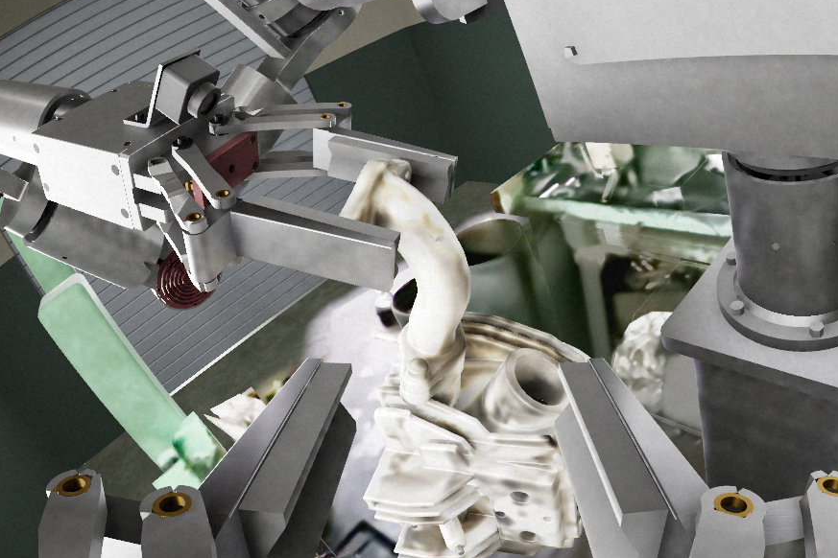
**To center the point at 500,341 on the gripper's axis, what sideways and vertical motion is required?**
Right: 2.4 centimetres / down: 4.4 centimetres

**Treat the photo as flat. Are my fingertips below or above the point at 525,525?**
Above

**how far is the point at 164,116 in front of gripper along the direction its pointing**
11.8 centimetres

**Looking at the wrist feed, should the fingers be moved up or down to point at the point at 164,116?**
Up

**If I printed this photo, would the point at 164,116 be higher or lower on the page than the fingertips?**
Higher

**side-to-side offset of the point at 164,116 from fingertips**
Left: 14.2 centimetres

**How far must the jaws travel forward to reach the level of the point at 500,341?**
15.5 centimetres

